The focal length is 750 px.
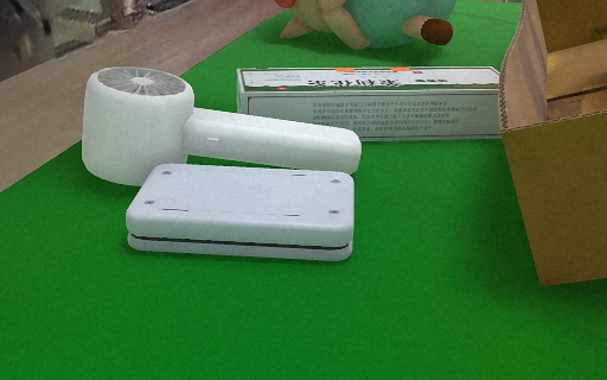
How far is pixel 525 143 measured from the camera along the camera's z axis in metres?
0.31

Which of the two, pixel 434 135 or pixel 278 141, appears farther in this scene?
pixel 434 135

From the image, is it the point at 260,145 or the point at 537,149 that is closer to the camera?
the point at 537,149

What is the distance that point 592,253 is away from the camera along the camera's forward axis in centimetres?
32.2

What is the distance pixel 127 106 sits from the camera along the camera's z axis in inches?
15.28

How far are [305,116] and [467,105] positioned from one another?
0.11m

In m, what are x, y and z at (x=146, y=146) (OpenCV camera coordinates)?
(-0.083, -0.023, 0.398)

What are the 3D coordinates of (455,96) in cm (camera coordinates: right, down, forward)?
(9.9, -6.1, 49.1)

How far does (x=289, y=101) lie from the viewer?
47.7 centimetres

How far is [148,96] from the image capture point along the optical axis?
15.38 inches

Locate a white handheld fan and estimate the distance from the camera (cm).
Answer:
[155,109], 39.2 cm

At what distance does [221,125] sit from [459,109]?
6.66 inches

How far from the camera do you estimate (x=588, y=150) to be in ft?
0.99

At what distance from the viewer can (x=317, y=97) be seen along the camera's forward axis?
0.48 meters

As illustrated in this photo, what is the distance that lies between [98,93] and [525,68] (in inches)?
10.59

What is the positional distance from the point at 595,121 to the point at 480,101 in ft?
0.67

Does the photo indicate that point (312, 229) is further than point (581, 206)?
Yes

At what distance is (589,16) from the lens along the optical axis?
0.69m
